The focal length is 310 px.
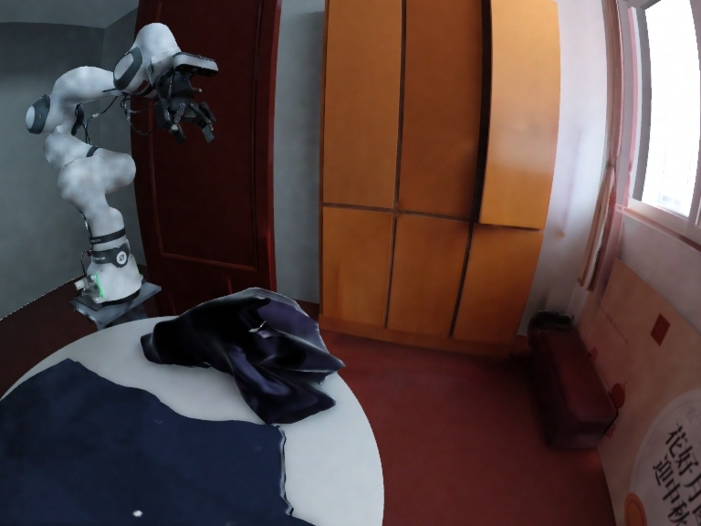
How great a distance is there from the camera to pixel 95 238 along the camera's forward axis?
23.94 inches

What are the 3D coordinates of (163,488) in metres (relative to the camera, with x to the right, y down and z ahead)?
(-0.255, 0.307, 0.286)

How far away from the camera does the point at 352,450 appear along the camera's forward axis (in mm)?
400

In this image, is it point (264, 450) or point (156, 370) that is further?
point (156, 370)

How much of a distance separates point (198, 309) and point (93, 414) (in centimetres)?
29.8

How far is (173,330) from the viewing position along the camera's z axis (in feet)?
1.663

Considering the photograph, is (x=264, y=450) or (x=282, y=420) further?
(x=282, y=420)

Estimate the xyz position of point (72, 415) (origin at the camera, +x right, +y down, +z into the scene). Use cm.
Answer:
(-50.7, 27.7, 34.9)

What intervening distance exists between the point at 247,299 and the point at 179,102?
0.432 meters

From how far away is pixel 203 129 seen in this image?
58.0 centimetres

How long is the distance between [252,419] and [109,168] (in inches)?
27.10

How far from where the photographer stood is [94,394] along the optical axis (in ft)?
1.348

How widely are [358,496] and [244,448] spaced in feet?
0.582

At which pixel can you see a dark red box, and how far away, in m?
[560,356], 1.260 m

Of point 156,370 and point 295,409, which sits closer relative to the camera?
point 295,409

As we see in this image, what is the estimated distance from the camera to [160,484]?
0.290m

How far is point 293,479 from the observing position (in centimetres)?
34.6

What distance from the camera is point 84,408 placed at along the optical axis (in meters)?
0.372
